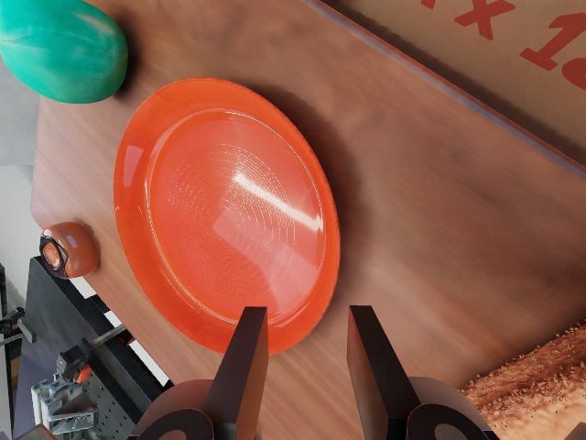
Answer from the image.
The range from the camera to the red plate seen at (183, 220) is 0.20 m.
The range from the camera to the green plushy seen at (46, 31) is 0.15 m.
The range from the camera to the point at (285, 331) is 0.17 m.
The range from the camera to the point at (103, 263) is 0.27 m.
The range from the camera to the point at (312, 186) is 0.14 m.
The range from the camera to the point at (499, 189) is 0.11 m.
